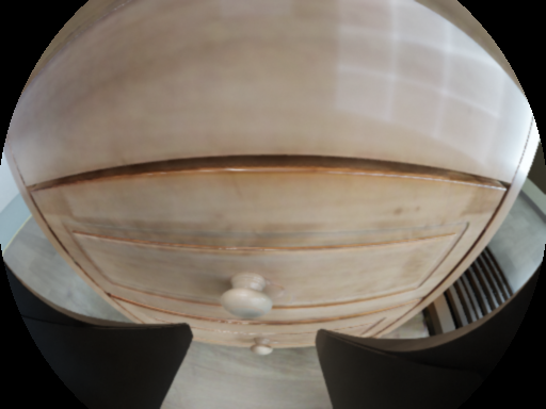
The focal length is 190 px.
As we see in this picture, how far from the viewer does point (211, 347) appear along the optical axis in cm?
32.4

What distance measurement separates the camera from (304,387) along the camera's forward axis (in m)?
0.255

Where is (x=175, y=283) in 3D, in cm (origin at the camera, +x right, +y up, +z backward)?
(-6.8, -5.6, -11.3)

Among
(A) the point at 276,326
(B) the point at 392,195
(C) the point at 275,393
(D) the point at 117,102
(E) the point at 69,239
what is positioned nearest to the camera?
(D) the point at 117,102

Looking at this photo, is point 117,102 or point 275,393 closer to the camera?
point 117,102

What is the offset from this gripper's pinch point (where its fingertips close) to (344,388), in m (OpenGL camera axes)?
(0.036, 0.007, 0.043)

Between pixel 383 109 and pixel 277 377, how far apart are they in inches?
17.70

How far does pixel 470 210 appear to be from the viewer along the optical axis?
0.244 ft

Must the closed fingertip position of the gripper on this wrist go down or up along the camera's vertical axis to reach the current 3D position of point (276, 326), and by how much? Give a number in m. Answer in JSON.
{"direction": "down", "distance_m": 0.051}

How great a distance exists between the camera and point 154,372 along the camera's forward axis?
44mm

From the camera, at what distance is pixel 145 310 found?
0.165 m

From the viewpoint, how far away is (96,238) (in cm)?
8.8

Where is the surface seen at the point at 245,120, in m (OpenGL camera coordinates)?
(-0.008, 0.025, -0.052)

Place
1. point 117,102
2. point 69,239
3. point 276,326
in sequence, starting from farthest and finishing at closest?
point 276,326
point 69,239
point 117,102

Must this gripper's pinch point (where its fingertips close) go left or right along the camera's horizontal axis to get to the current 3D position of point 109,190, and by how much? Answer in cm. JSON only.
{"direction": "left", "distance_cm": 6.5}

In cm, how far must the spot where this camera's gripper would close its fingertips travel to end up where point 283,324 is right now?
9.2

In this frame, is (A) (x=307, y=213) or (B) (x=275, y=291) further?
(B) (x=275, y=291)

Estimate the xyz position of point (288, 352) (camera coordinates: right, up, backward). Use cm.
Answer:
(3.4, -32.0, -32.4)

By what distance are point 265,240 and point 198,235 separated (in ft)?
0.103

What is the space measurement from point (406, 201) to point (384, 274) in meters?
0.063

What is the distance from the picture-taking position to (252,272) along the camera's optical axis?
99 millimetres

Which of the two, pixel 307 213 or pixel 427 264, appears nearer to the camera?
pixel 307 213

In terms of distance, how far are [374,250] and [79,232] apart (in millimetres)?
199

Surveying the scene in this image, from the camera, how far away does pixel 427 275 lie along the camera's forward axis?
0.121m

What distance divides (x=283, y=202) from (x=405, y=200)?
0.181 ft

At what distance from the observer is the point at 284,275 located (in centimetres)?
10.1

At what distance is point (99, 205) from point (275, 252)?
0.097 meters
